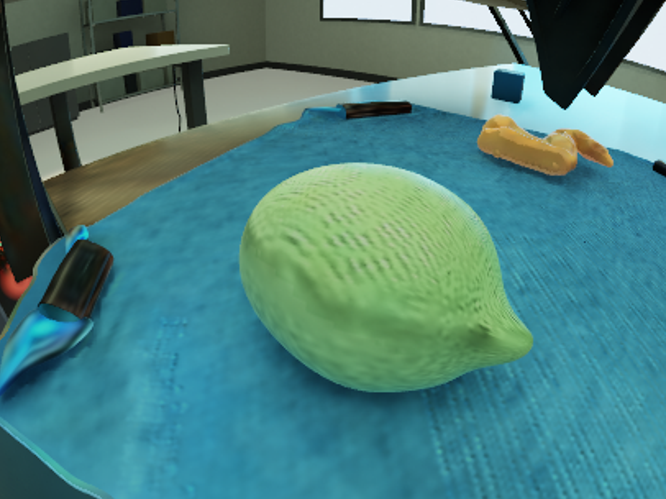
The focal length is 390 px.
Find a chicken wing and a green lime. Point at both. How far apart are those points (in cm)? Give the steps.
Chicken wing: at (496, 143), depth ~ 19.0 cm
Green lime: at (363, 315), depth ~ 5.4 cm
Offset in the image plane ~ 8.9 cm
Depth offset = 19.0 - 5.4 = 13.6 cm
Straight-line distance = sqrt(offset in the image plane**2 + depth offset**2) = sqrt(8.9**2 + 13.6**2) = 16.3 cm
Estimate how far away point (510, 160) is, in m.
0.189
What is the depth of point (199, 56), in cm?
84.4
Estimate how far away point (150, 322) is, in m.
0.089
